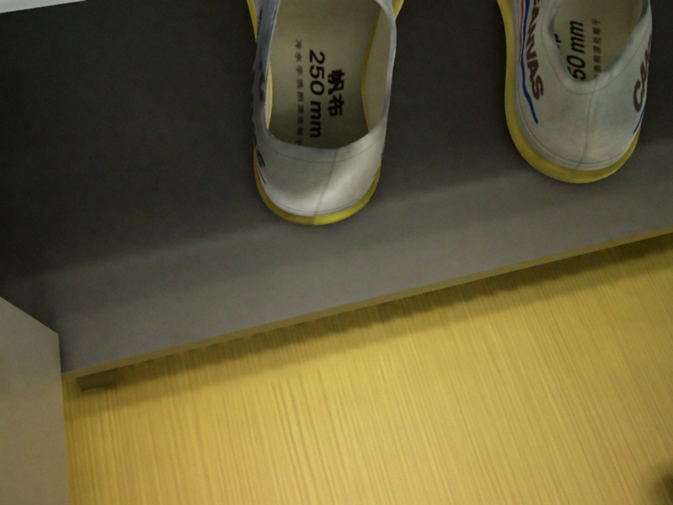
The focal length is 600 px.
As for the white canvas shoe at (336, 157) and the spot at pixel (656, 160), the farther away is the spot at pixel (656, 160).
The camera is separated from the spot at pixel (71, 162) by 31.8 centimetres.
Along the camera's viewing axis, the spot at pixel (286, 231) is 31.1 centimetres out.
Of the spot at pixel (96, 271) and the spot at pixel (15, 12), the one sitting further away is the spot at pixel (15, 12).
